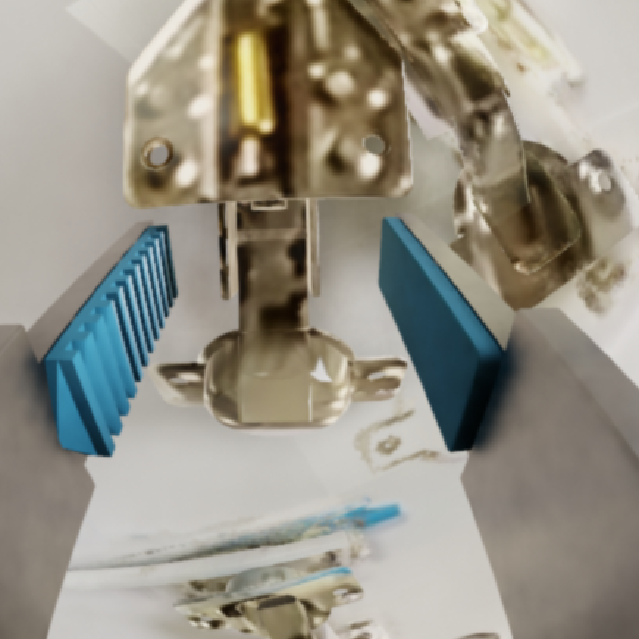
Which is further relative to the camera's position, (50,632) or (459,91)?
(50,632)

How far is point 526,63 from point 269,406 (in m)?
0.11

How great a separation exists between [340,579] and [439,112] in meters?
0.13

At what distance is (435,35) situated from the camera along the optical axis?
7.1cm

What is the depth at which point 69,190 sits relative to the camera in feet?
0.30

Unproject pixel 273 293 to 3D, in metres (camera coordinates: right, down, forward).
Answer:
(-0.010, -0.006, 0.087)

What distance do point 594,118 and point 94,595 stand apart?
256 millimetres

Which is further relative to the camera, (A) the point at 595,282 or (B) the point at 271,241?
(A) the point at 595,282

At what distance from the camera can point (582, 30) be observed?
89 millimetres

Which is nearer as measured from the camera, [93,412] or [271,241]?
[93,412]

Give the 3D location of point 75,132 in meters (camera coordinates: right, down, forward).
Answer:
(-0.063, -0.049, 0.089)

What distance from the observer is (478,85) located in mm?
74

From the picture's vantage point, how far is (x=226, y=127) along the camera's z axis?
6.8cm

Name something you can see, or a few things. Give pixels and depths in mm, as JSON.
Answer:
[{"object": "silver cabinet hinge", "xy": [221, 107], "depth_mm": 67}, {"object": "long thin whitish strip", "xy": [204, 572], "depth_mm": 121}]

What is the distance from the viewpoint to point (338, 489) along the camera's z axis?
0.405ft

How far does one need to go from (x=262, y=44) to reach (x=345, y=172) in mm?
29

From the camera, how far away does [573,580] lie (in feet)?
0.09

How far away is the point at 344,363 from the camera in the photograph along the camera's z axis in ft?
0.30
